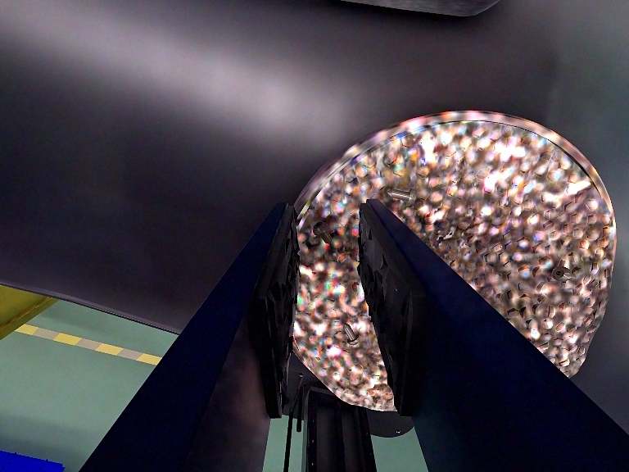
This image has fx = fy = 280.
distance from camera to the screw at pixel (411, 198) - 8.9 centimetres
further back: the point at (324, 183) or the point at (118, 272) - the point at (118, 272)
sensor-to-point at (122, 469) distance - 1.9 centimetres
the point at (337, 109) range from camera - 11.0 centimetres
